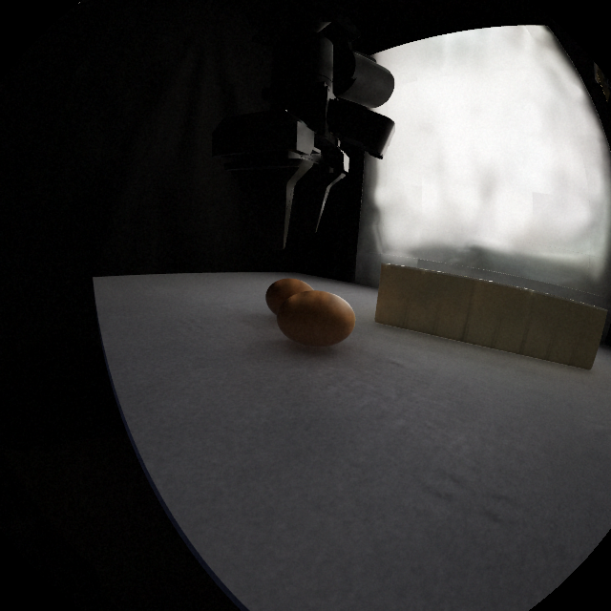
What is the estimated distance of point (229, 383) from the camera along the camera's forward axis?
0.132 m

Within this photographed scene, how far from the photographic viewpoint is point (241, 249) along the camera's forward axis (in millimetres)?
1035

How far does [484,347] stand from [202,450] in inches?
10.74

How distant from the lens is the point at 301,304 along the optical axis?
183mm

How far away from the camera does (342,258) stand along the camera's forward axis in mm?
968

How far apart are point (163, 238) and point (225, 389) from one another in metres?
0.947

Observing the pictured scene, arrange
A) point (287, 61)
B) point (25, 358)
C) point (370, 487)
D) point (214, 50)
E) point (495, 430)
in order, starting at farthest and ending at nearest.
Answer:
point (214, 50)
point (25, 358)
point (287, 61)
point (495, 430)
point (370, 487)

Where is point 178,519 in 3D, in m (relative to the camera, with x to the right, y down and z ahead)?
(-0.035, 0.060, 0.049)

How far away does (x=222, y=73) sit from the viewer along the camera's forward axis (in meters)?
0.785

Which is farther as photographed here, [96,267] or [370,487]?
[96,267]

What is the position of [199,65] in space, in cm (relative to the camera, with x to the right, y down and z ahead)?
(-46.2, -104.2, 72.0)

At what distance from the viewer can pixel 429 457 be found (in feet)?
0.275

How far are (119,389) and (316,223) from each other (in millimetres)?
243

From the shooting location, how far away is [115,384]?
0.107m

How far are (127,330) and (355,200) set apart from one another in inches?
36.74

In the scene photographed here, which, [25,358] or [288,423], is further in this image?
[25,358]

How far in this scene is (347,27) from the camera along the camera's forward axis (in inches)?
5.57
